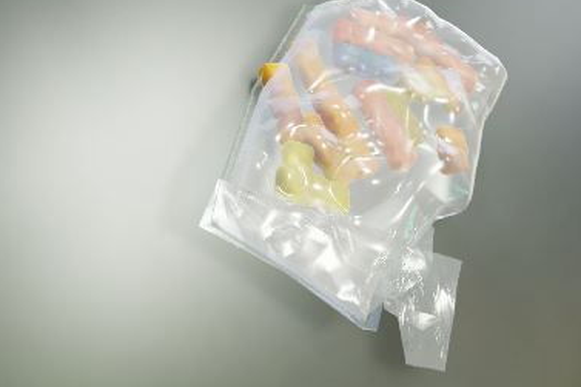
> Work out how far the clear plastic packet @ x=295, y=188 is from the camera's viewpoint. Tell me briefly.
Depth: 32.2 centimetres.
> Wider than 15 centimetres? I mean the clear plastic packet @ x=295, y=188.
No.
